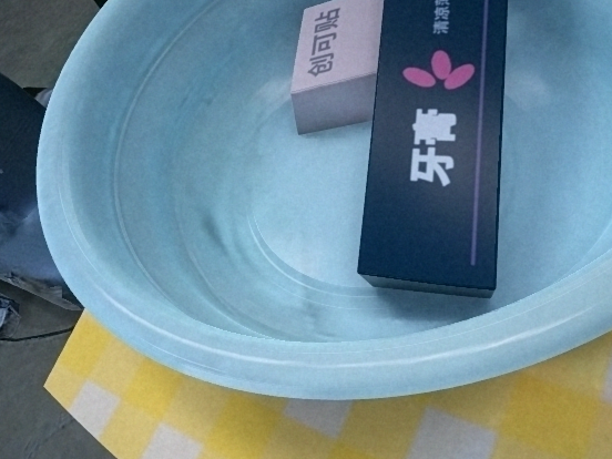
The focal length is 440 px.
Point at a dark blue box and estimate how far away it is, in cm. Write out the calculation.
Pixel: (406, 194)
Endpoints: (374, 101), (503, 106)
Apparent size = √((503 - 374)² + (106 - 101)²) = 129 px
Real size ≈ 4.9 cm
Depth = focal length × real size / apparent size = 440 × 4.9 / 129 = 16.7 cm
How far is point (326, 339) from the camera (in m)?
0.188
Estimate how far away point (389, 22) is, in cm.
18.7
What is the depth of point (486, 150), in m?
0.163
